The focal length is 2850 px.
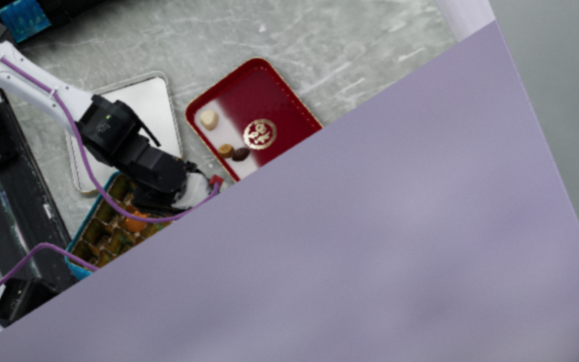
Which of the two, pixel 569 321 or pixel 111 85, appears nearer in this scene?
pixel 569 321

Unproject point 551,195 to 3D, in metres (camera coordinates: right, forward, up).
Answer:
(0.361, 3.928, -0.020)

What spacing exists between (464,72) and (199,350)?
53.5 cm

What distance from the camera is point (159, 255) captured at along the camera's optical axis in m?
3.606

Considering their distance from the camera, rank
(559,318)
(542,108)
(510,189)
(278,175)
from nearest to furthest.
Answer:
(278,175), (510,189), (559,318), (542,108)

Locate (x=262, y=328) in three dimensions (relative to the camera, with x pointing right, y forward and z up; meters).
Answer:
(-0.036, 3.848, -0.200)

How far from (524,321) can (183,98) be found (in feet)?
2.736

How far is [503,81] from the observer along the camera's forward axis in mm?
3685

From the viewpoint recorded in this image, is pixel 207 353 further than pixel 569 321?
No

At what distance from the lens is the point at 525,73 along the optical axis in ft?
17.814

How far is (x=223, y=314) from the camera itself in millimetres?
3777

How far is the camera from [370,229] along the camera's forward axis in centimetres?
379.0

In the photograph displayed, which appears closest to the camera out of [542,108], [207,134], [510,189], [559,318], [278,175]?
[278,175]

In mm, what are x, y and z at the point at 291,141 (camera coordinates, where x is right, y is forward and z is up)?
(2, 4608, 64)

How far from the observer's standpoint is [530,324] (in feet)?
13.633

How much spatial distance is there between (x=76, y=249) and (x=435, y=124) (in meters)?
1.047

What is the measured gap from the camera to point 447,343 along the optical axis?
13.435 ft

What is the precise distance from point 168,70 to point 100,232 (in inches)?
12.27

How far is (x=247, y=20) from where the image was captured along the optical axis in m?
4.739

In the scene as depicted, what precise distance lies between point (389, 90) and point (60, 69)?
1.312m

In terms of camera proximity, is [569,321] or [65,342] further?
[569,321]

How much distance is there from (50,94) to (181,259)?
2.371ft

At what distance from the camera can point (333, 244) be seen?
148.62 inches
